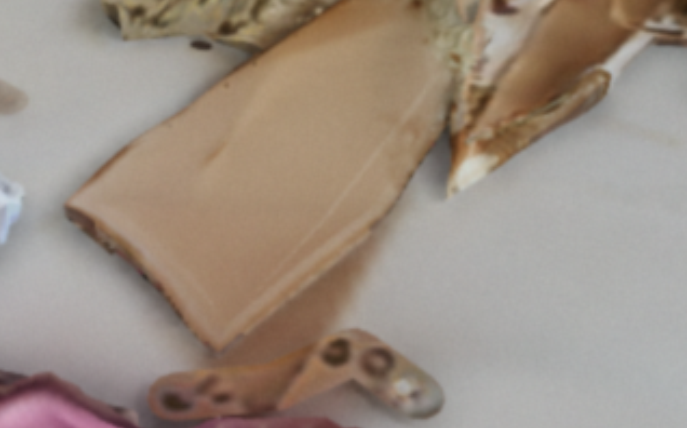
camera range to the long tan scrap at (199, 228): 22 cm
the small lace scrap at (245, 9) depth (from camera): 29 cm
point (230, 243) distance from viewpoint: 22 cm
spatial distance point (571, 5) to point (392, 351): 13 cm
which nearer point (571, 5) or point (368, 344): point (368, 344)
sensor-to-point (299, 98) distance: 26 cm
